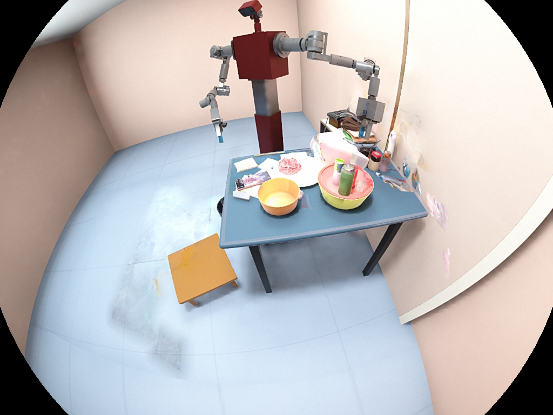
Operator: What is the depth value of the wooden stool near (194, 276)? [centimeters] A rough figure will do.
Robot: 119cm.
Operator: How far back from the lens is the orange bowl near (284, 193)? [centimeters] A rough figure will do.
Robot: 87cm.
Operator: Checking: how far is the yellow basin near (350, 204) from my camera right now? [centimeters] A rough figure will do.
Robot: 74cm.
